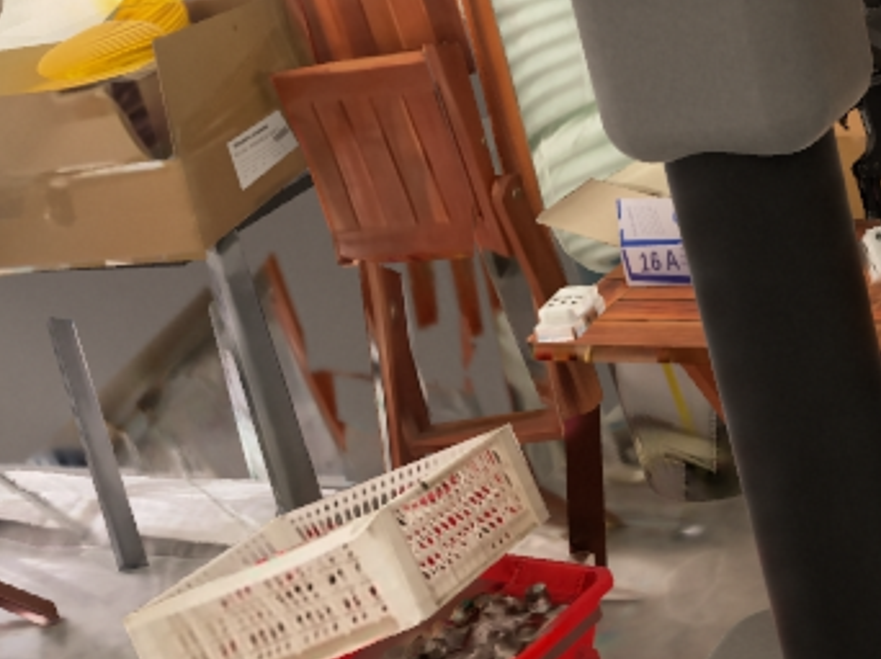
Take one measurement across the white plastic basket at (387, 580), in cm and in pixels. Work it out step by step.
Real size ≈ 51.8 cm
Edges: (139, 655), (538, 493)
Apparent size = √((538 − 139)² + (655 − 493)²) = 431 px
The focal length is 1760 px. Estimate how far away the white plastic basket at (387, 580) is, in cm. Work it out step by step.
Depth = focal length × real size / apparent size = 1760 × 51.8 / 431 = 211.5 cm
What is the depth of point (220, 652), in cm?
208.2
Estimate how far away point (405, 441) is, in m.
2.480
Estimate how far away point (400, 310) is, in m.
2.391
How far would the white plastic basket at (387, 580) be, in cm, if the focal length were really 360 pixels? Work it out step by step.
Depth = focal length × real size / apparent size = 360 × 51.8 / 431 = 43.3 cm
